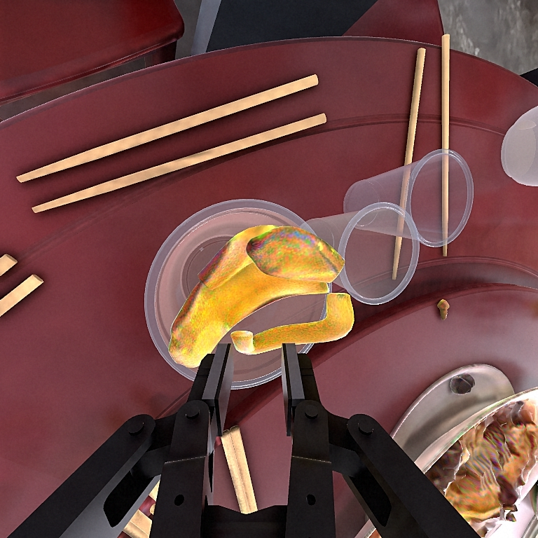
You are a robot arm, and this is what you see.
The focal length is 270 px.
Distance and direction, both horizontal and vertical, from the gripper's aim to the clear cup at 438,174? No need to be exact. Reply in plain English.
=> Go 14 centimeters to the right and 8 centimeters up.
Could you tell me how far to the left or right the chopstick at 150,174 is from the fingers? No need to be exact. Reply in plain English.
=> 8 centimeters to the left to line up with the chopstick at 150,174.
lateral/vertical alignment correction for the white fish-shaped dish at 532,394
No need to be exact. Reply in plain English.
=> 34 centimeters to the right and 18 centimeters down in the gripper's own frame.
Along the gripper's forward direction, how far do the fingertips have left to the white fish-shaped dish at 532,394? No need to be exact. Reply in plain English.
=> 14 centimeters or so.
